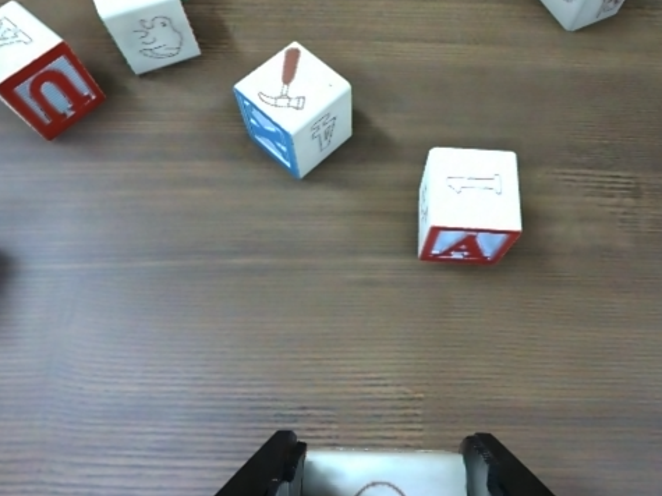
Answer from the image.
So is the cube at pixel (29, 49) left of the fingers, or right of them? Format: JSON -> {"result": "left"}
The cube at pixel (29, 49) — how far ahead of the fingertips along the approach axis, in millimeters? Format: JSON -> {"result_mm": 108}
